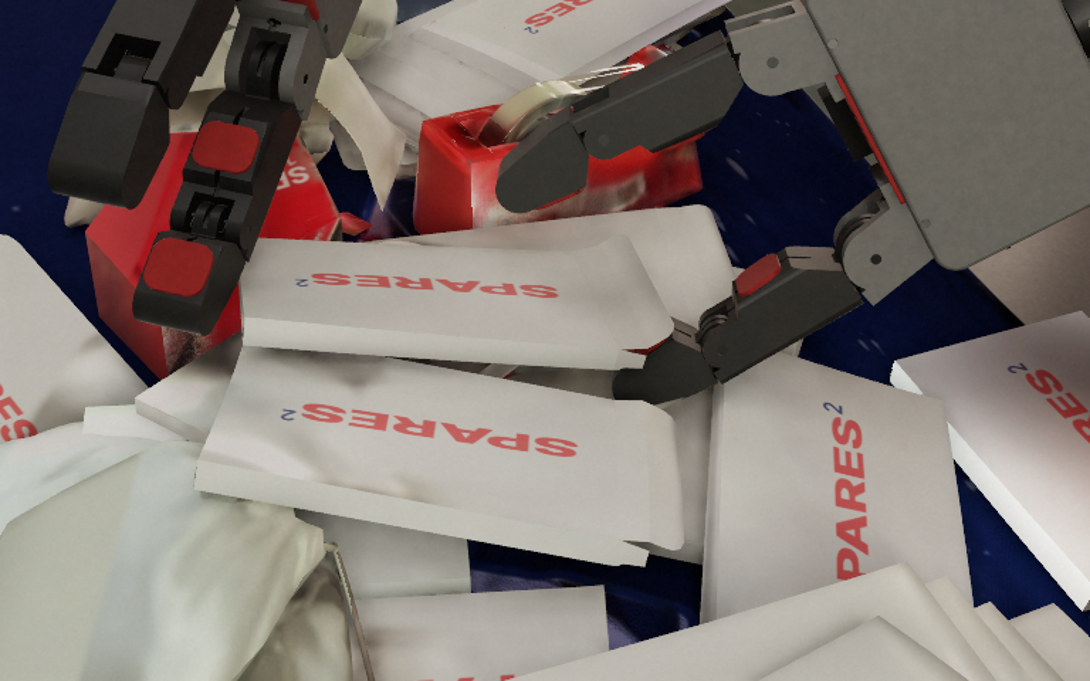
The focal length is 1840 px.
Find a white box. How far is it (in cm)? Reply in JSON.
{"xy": [557, 483], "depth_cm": 88.8}
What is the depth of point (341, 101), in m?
1.20
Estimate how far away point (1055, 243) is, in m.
1.81
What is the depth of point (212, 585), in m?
0.81
